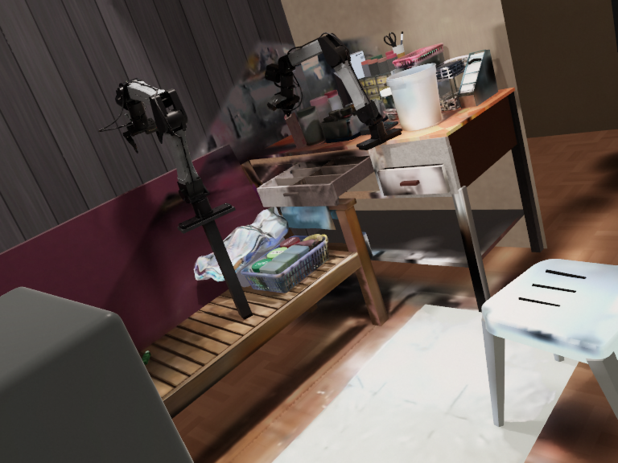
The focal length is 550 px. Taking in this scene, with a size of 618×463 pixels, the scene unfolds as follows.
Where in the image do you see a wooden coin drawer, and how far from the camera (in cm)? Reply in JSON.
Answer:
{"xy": [344, 171], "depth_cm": 244.8}

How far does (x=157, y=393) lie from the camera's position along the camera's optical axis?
113.1 centimetres

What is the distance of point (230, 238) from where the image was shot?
2391 millimetres

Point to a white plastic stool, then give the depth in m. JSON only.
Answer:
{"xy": [586, 314], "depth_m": 1.460}

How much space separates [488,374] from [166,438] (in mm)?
1021

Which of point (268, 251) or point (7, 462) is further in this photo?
point (268, 251)

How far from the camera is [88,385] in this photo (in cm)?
102.4

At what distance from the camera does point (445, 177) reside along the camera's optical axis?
85.05 inches

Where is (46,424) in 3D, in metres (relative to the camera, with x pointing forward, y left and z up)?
(0.972, 0.463, -0.341)

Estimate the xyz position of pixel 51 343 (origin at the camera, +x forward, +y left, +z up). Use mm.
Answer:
(1010, 471, -206)

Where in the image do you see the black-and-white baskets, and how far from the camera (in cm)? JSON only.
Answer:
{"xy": [456, 88], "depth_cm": 259.0}

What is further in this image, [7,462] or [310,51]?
[310,51]

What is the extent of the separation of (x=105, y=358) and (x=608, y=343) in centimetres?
114.9

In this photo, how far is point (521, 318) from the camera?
153.4 cm

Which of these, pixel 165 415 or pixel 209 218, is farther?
pixel 209 218

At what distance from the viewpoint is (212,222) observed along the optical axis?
203.2cm

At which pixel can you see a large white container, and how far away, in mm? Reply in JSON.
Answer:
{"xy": [412, 83], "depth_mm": 2195}

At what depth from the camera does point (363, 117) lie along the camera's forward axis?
2248 millimetres

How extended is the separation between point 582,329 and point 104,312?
3.777 ft

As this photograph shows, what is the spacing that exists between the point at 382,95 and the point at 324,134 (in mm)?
325

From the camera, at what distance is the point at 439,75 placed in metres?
2.435
